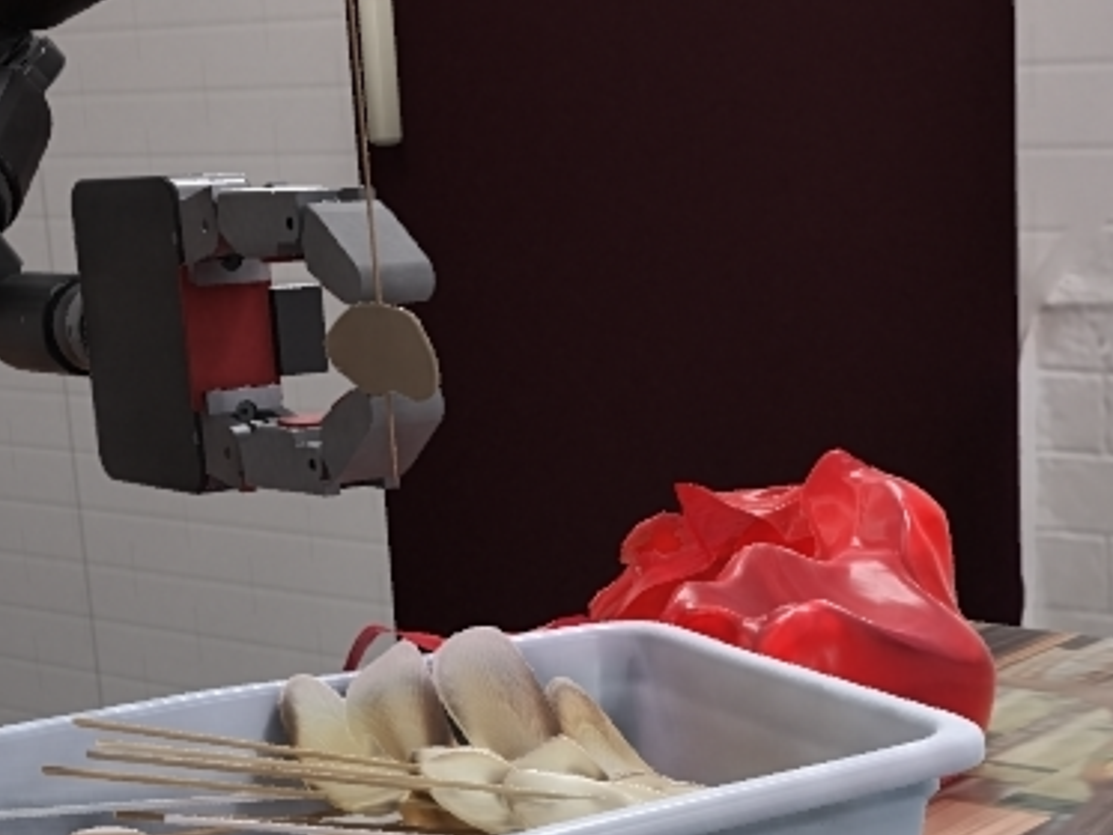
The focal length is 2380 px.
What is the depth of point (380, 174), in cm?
277.2
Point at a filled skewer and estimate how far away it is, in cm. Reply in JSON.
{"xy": [562, 797], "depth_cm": 81.0}
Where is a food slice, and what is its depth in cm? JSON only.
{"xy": [392, 344], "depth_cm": 95.6}
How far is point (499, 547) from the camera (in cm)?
280.3
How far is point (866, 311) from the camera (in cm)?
244.4
